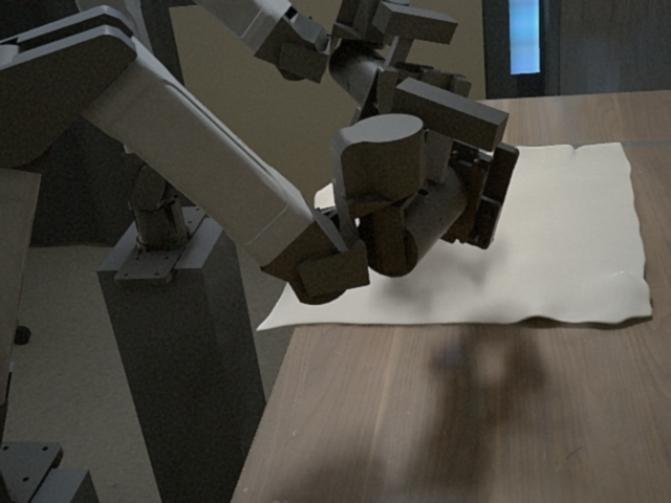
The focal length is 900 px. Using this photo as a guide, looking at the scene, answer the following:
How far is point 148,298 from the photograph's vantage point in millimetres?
1151

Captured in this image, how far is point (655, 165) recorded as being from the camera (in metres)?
1.215

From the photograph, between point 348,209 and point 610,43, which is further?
point 610,43

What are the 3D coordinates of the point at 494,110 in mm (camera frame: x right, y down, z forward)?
(126, -112, 715)

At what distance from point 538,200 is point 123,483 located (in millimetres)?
1339

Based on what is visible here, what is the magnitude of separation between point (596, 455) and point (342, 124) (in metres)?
2.123

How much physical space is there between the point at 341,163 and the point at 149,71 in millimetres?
158

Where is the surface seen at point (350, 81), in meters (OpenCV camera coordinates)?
(0.017, -0.189, 0.999)

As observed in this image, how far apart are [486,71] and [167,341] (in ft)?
5.725

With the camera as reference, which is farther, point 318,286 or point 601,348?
point 601,348

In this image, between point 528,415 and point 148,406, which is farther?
point 148,406

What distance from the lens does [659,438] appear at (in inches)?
29.55

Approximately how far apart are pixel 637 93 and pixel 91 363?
170.2cm

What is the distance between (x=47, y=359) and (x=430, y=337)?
6.294ft

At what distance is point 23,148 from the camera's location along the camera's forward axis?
58.5 centimetres

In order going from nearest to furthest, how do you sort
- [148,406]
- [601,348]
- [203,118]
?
1. [203,118]
2. [601,348]
3. [148,406]

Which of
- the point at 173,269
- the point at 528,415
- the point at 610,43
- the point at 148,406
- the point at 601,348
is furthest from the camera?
the point at 610,43

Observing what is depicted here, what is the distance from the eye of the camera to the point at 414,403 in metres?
0.829

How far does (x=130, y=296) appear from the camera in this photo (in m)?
1.154

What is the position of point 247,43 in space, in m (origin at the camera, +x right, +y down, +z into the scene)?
(-0.098, -0.232, 1.005)

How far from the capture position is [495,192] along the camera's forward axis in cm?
79.1

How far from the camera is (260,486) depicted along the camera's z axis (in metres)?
0.757

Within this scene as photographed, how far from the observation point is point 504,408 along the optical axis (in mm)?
809
